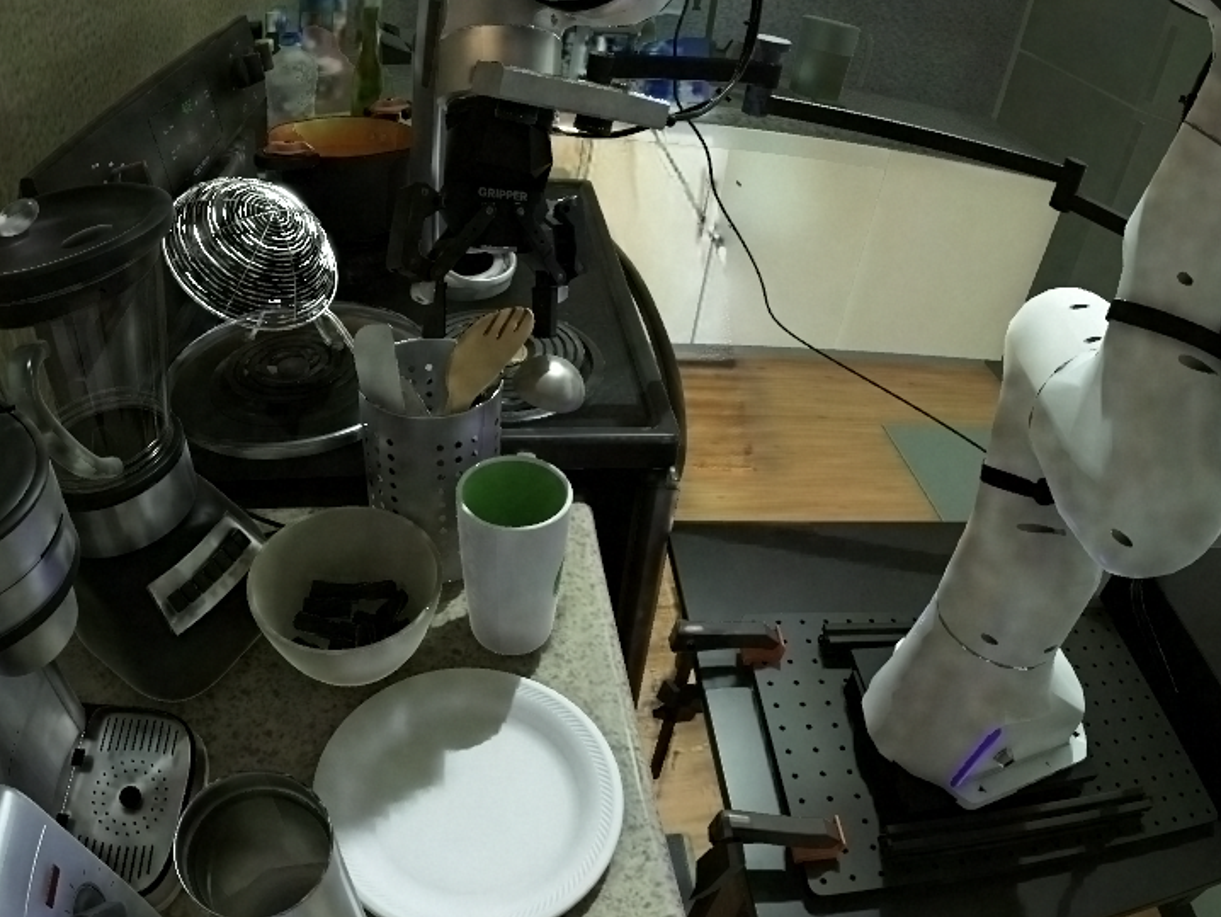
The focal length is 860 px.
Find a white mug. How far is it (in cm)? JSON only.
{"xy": [500, 521], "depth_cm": 67.0}
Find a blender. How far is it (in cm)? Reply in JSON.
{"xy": [111, 393], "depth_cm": 45.8}
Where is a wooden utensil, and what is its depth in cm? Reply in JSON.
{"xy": [471, 376], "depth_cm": 59.2}
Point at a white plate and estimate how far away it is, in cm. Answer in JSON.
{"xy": [536, 807], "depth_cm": 58.2}
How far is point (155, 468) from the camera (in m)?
0.522
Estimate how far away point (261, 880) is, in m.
0.411
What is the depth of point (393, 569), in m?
0.679
